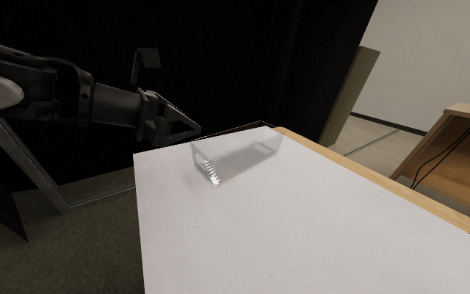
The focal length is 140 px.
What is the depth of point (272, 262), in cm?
20.1
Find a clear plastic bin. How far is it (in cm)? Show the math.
Location: (230, 146)
Endpoints: (194, 166), (281, 141)
Span in pixels = sqrt((281 - 194)**2 + (166 - 141)**2) = 91 px
Real span ~ 25.2 cm
Depth = focal length * real span / span in pixels = 140 * 25.2 / 91 = 38.8 cm
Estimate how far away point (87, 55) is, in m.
0.88
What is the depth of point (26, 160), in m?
0.70
